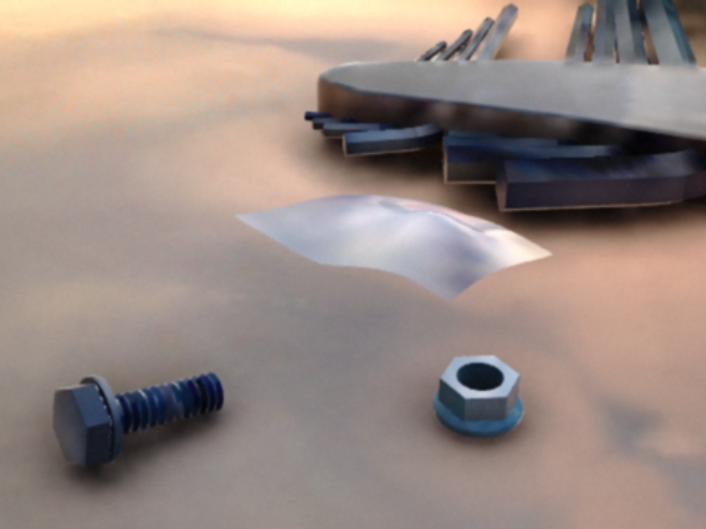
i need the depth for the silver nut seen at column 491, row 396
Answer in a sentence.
It's 134 mm away.
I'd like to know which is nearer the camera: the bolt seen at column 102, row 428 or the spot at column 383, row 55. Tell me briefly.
Should be the bolt seen at column 102, row 428.
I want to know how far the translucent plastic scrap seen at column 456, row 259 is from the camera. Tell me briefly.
Approximately 168 mm.
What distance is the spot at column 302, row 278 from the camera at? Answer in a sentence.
I'd estimate 174 mm.
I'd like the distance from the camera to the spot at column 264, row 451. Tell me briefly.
Approximately 134 mm.
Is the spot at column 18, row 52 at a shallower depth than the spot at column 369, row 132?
no
